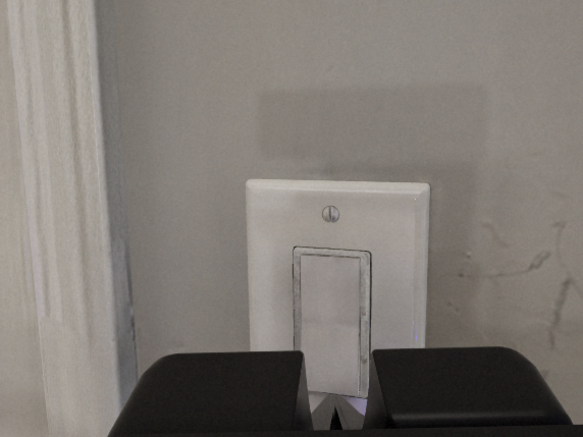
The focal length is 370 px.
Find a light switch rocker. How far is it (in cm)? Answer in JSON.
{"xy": [324, 350], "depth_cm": 16.1}
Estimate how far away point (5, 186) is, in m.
0.21
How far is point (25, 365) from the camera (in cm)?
22.6
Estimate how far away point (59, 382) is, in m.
0.20
